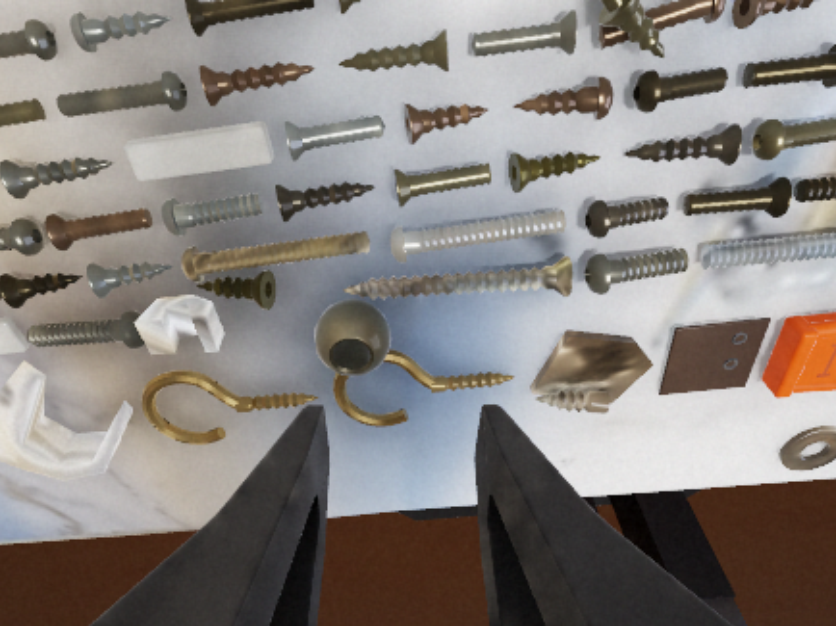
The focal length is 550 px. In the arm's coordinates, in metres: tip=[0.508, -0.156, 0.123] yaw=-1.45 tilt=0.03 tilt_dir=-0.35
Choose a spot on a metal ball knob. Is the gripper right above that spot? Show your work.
Metal ball knob: at (361, 345)
Spot straight below the gripper: (398, 300)
Offset right in the image ≈ -0.009 m
Offset up in the image ≈ -0.009 m
Image right, in the arm's axes = (cos(yaw), sin(yaw)) = (cos(-1.45), sin(-1.45)) = (0.121, -0.993)
Image up, in the arm's axes = (-sin(yaw), cos(yaw)) = (0.993, 0.121)
Move = offset right · image right + offset up · image up = -0.009 · (0.121, -0.993) + (-0.009) · (0.993, 0.121) = (-0.010, 0.008) m
Goal = tip + move = (0.508, -0.156) + (-0.010, 0.008) = (0.498, -0.148) m
Length of the move = √((-0.010)² + 0.008²) = 0.013 m
Lined up (within 0.02 m)? 0.013 < 0.02, so yes
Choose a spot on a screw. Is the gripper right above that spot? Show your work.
Screw: at (761, 139)
Spot straight below the gripper: (398, 300)
Offset right in the image ≈ 0.067 m
Offset up in the image ≈ 0.037 m
Image right, in the arm's axes = (cos(yaw), sin(yaw)) = (cos(-1.45), sin(-1.45)) = (0.121, -0.993)
Image up, in the arm's axes = (-sin(yaw), cos(yaw)) = (0.993, 0.121)
Move = offset right · image right + offset up · image up = 0.067 · (0.121, -0.993) + 0.037 · (0.993, 0.121) = (0.045, -0.062) m
Goal = tip + move = (0.508, -0.156) + (0.045, -0.062) = (0.553, -0.218) m
Length of the move = √(0.045² + (-0.062)²) = 0.077 m
Lined up (within 0.02 m)? 0.077 ≥ 0.02, so no
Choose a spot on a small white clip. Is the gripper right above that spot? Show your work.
Small white clip: at (174, 316)
Spot straight below the gripper: (398, 300)
Offset right in the image ≈ -0.051 m
Offset up in the image ≈ -0.001 m
Image right, in the arm's axes = (cos(yaw), sin(yaw)) = (cos(-1.45), sin(-1.45)) = (0.121, -0.993)
Image up, in the arm's axes = (-sin(yaw), cos(yaw)) = (0.993, 0.121)
Move = offset right · image right + offset up · image up = -0.051 · (0.121, -0.993) + (-0.001) · (0.993, 0.121) = (-0.007, 0.051) m
Goal = tip + move = (0.508, -0.156) + (-0.007, 0.051) = (0.501, -0.105) m
Length of the move = √((-0.007)² + 0.051²) = 0.051 m
Lined up (within 0.02 m)? 0.051 ≥ 0.02, so no
